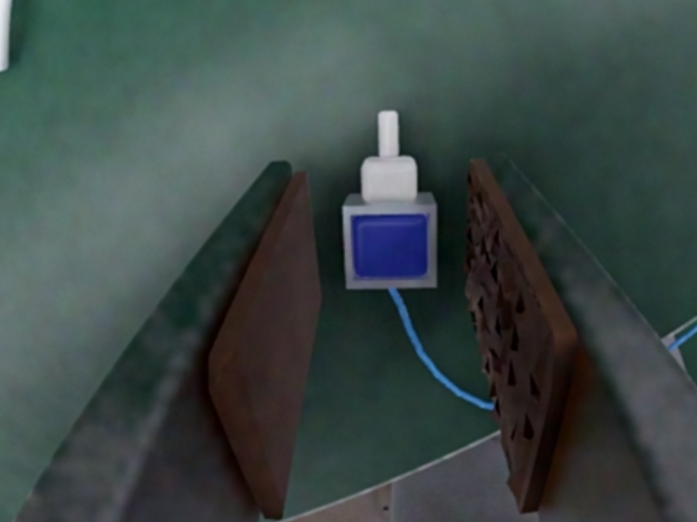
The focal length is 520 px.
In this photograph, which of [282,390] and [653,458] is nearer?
[653,458]

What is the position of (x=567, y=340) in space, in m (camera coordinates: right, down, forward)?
(0.017, 0.007, 0.039)

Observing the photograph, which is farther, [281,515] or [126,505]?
[281,515]

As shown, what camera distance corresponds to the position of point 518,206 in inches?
2.38

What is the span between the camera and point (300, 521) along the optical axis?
591mm

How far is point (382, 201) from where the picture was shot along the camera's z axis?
85 mm

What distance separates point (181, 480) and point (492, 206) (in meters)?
0.048

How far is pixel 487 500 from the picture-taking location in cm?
42.3

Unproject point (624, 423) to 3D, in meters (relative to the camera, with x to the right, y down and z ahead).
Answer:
(0.018, 0.011, 0.030)

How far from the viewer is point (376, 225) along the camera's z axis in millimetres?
84

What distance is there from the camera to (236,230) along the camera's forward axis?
0.059 meters

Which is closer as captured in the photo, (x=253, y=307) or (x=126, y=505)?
(x=126, y=505)

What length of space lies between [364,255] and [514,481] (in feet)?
0.147

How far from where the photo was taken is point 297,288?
7.1 centimetres

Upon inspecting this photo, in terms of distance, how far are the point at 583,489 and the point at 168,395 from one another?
1.30 inches

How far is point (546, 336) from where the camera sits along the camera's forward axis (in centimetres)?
4.1

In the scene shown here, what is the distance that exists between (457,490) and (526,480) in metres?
0.444

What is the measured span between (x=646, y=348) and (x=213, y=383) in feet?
0.112

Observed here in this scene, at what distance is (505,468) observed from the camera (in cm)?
47.4

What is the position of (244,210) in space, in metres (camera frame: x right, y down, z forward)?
(-0.013, -0.006, 0.065)
